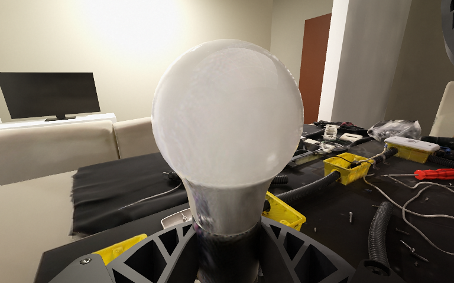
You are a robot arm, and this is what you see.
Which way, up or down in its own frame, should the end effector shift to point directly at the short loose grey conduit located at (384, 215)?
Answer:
Down
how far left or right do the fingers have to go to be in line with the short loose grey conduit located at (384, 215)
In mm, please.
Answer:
258 mm to the right
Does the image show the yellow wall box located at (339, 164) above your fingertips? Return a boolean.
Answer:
True
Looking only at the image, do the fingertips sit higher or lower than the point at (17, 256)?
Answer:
Higher
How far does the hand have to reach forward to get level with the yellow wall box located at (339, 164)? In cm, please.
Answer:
36.3 cm
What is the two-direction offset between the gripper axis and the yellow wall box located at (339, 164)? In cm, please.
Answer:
25.8 cm to the right, 3.9 cm down
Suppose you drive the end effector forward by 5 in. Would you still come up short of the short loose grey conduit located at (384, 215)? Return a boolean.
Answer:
True
